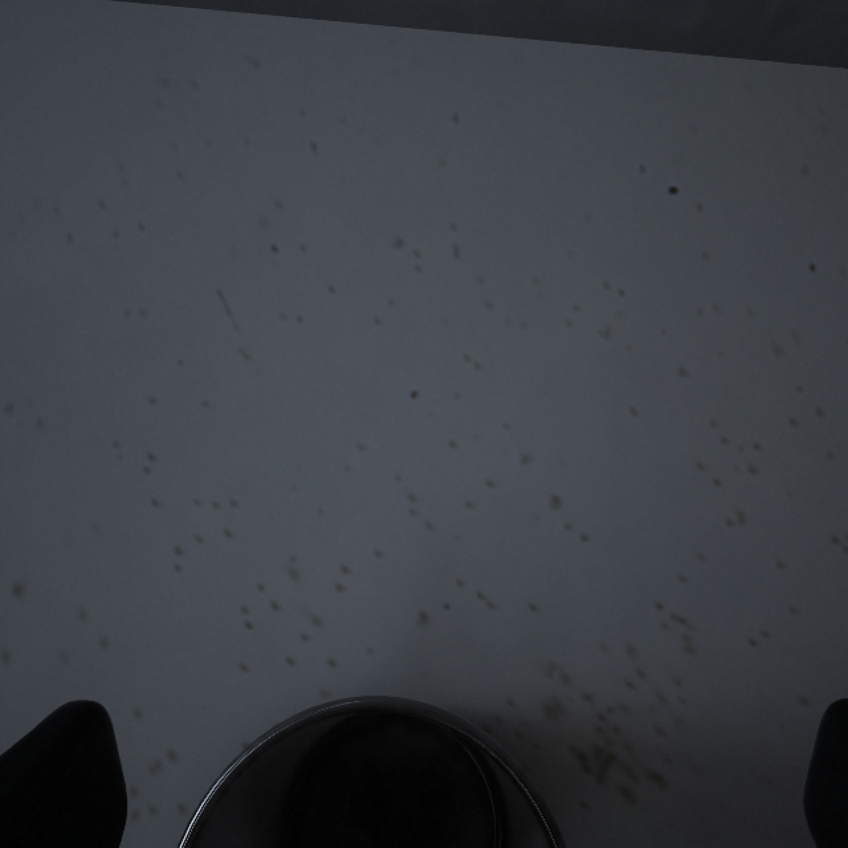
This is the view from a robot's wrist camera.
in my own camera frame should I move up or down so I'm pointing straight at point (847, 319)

Up

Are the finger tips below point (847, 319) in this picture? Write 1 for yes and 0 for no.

1

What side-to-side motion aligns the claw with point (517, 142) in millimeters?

Right 32 millimeters

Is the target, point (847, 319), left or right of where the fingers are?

Right

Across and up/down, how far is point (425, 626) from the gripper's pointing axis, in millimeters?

Left 5 millimeters / down 55 millimeters

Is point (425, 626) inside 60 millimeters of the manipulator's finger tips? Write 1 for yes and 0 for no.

0

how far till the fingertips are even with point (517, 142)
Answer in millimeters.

226 millimeters

